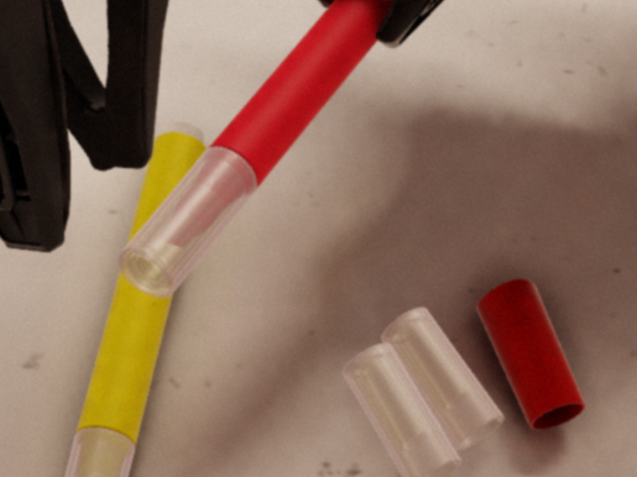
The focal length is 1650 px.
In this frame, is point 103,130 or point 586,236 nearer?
point 103,130

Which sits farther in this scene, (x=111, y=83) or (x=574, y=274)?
(x=574, y=274)

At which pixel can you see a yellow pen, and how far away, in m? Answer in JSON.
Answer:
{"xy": [134, 318], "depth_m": 0.418}

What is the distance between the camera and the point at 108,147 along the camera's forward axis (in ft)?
1.157

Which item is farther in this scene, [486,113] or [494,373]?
[486,113]

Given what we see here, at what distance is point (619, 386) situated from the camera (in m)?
0.458

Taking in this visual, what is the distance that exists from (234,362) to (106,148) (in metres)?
0.101

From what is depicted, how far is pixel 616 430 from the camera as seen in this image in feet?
1.478

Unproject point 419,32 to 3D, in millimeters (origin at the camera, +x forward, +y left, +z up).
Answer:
(511, -31, 64)

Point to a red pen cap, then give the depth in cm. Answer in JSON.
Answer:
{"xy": [541, 398], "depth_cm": 43.4}

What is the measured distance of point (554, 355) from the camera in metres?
0.439

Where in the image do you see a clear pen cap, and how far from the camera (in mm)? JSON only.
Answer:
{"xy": [374, 381], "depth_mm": 426}

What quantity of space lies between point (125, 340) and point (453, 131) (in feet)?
0.433

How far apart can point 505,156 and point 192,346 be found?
0.388ft

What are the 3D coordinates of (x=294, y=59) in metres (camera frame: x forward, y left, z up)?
(0.403, 0.006, 0.044)

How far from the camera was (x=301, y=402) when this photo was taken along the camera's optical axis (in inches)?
17.09

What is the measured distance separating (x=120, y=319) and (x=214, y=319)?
32mm

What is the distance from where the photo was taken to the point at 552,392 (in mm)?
433

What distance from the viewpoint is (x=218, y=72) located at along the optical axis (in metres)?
0.486

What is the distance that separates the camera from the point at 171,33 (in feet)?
1.608
